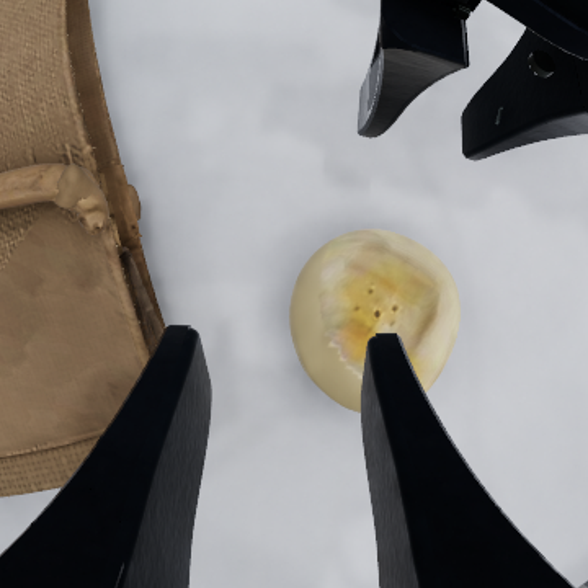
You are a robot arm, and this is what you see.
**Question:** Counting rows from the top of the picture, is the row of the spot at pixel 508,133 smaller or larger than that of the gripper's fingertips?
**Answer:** smaller

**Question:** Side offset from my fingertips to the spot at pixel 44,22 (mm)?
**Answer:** left: 104 millimeters

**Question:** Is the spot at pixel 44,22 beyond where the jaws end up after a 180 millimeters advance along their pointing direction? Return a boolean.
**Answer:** false

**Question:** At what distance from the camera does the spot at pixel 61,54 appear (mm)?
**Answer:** approx. 180 millimeters

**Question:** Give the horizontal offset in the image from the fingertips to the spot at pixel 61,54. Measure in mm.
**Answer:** left: 92 millimeters

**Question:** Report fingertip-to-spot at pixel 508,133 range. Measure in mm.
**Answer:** approx. 106 millimeters

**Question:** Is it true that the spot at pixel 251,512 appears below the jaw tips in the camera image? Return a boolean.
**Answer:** true

